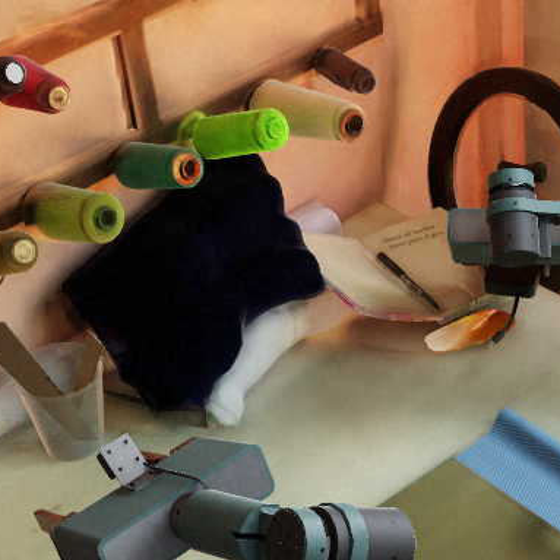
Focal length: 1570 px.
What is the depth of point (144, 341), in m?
1.850
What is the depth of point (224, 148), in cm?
184.4
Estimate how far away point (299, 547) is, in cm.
107.3
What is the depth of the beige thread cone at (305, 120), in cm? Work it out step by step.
Physical size ≈ 6.0 cm
Edges: (301, 138), (313, 90)
Size in pixels = √((313 - 301)² + (138 - 90)²) = 49 px
Depth = focal length · physical size / size in pixels = 1570 · 6.0 / 49 = 192.2 cm
